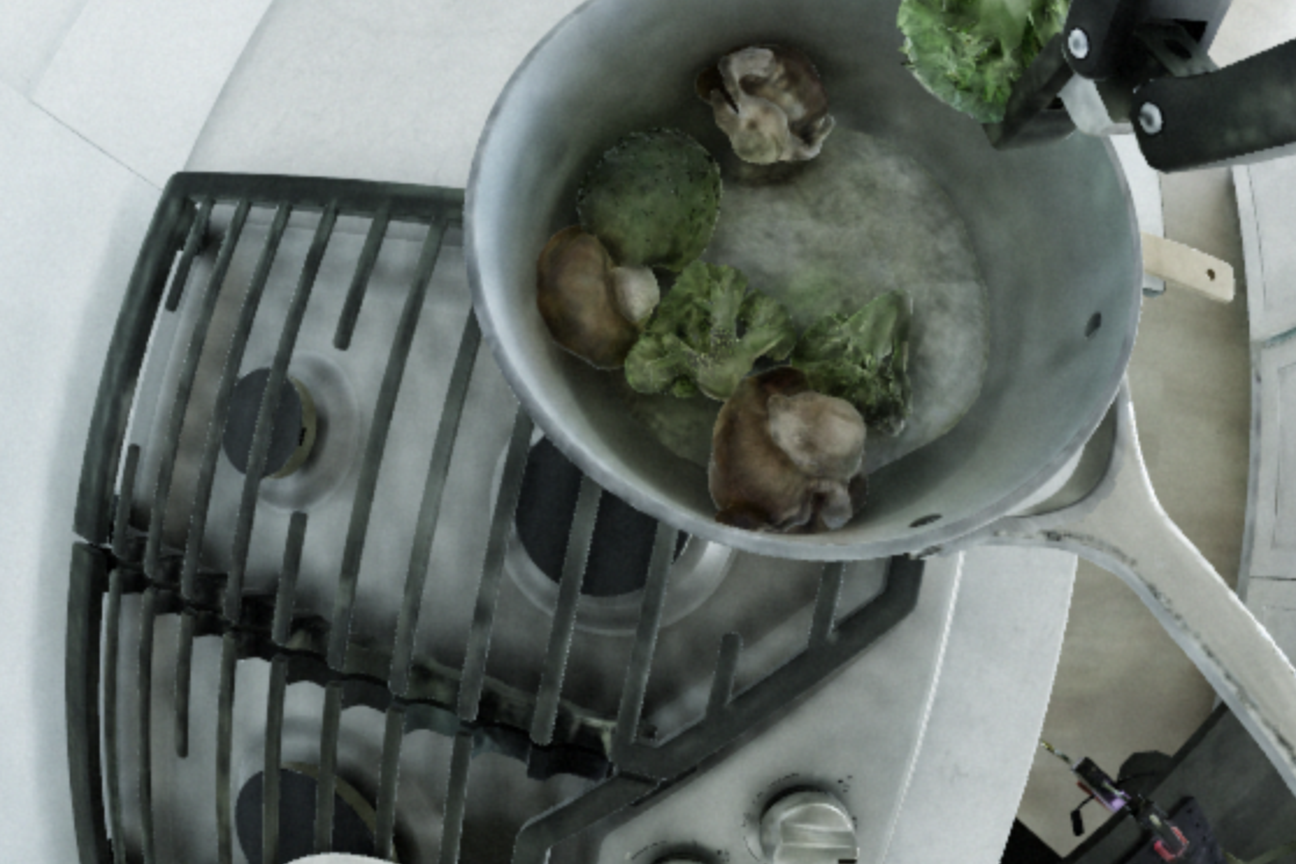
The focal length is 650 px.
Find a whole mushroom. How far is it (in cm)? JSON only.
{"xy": [577, 265], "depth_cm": 22.4}
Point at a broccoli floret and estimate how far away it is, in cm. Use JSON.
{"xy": [667, 365], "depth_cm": 22.4}
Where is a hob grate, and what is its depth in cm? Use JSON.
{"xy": [586, 807], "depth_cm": 24.3}
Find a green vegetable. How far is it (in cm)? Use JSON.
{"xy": [1002, 3], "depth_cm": 10.3}
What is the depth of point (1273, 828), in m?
0.411
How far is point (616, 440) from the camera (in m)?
0.250
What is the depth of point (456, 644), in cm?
32.0
